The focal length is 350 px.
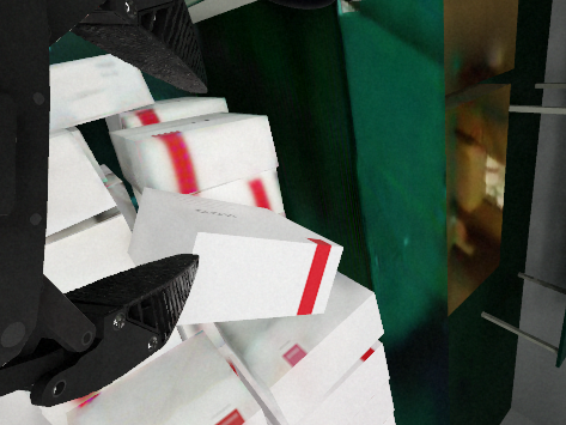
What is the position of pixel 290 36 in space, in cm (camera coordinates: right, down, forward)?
(2.0, -33.8, 66.0)

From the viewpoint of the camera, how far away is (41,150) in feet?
0.254

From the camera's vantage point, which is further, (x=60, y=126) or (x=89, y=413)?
(x=60, y=126)

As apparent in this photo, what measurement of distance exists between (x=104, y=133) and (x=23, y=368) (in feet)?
1.667

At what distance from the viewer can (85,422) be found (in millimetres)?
341

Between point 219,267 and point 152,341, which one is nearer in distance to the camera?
point 152,341

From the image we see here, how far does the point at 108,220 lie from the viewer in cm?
32.7

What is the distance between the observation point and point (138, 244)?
31.8 cm

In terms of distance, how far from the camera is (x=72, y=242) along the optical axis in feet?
1.043

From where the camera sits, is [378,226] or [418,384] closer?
[378,226]

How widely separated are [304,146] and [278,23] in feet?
0.789

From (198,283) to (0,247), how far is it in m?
0.168

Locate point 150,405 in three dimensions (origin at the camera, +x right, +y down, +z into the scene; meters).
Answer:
(-0.113, 0.170, 0.338)

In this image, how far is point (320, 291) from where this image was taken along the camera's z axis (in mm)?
298

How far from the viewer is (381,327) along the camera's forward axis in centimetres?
37.2

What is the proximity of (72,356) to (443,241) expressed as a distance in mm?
1219

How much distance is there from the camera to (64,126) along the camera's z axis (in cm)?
40.5
